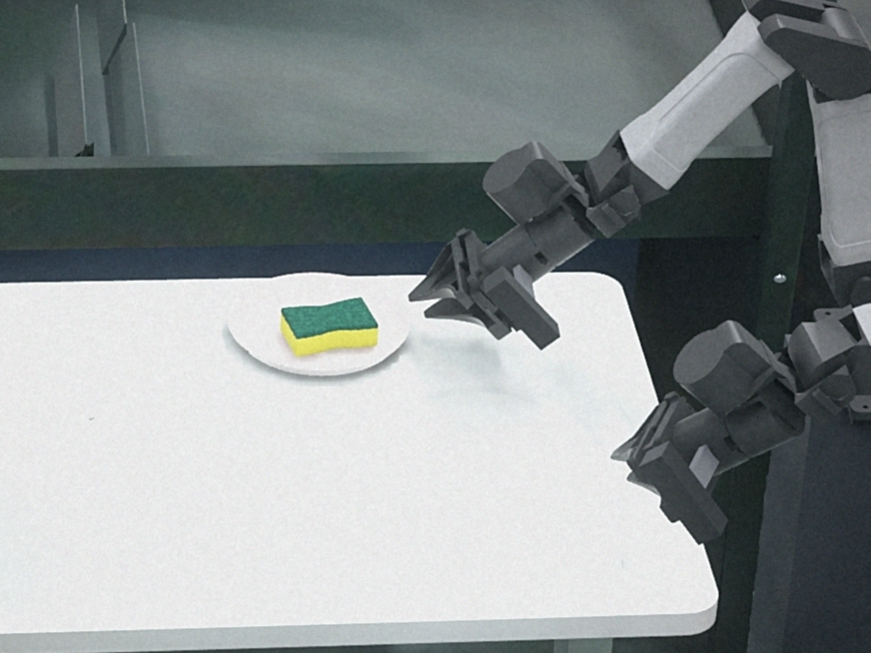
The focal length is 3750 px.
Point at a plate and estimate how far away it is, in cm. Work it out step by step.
Pixel: (267, 344)
Edge pixels: (227, 324), (409, 324)
Span in pixels = 409 − 227 = 182 px
Actual span ≈ 18.6 cm
Depth = focal length × actual span / span in pixels = 3750 × 18.6 / 182 = 383.2 cm
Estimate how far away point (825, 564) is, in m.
3.941
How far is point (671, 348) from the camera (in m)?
4.856
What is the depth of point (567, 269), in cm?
498.4
